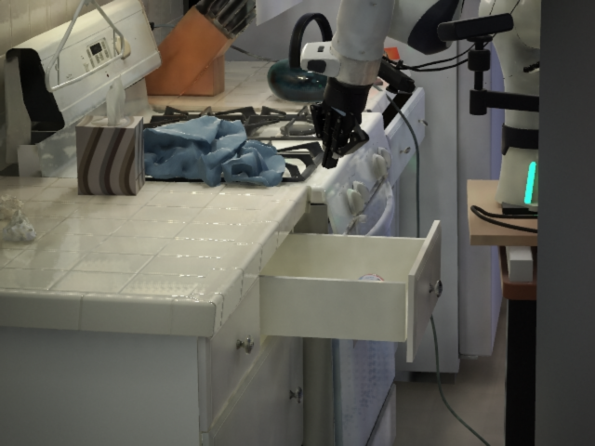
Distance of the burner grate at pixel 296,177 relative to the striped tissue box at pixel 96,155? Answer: 0.4 meters.
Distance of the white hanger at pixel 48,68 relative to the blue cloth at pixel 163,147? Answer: 0.6 meters.
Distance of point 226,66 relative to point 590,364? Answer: 3.5 meters.
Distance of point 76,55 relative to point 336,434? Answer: 0.9 meters.
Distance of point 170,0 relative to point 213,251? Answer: 2.0 meters.
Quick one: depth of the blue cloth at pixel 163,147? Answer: 3.5 meters.
